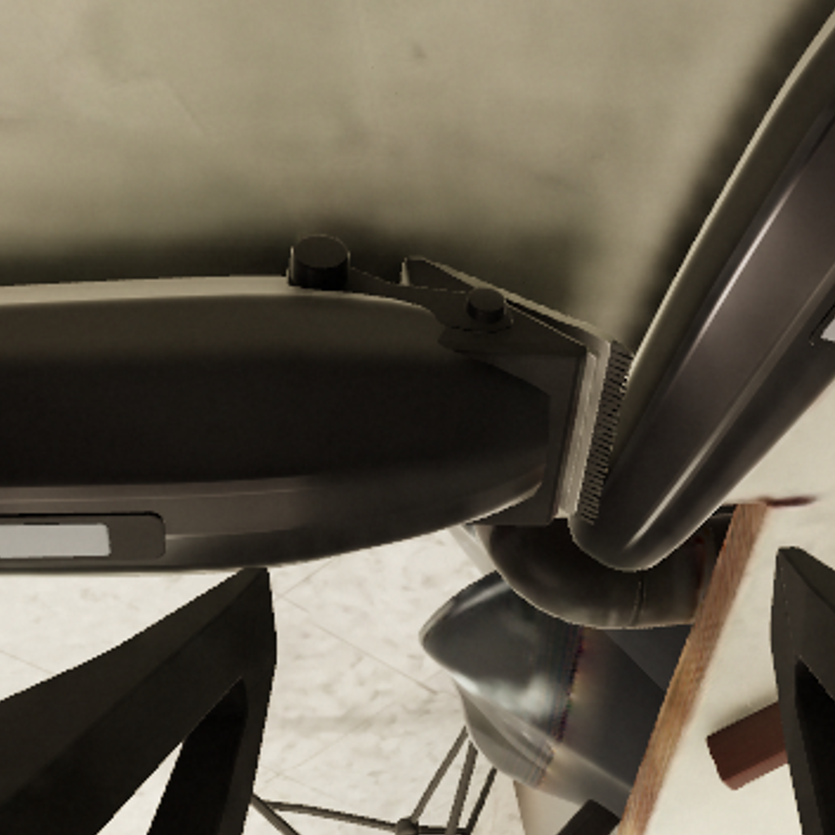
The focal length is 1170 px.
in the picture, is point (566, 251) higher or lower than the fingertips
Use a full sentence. In the picture, point (566, 251) appears higher than the fingertips.
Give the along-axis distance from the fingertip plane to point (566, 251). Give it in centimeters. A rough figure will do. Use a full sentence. Measured along the approach axis, the fingertips are short of point (566, 251) by 9 centimeters.
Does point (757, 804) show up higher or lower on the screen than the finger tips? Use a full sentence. In the image, point (757, 804) appears lower than the finger tips.
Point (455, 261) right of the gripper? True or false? false
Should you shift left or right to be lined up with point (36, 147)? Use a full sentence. The lateral correction needed for point (36, 147) is to the left.
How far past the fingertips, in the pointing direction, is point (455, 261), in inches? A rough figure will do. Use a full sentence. The axial distance from the jaws to point (455, 261) is 3 inches.
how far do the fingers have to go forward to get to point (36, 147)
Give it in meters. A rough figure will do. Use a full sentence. The axial distance from the jaws to point (36, 147) is 0.06 meters.
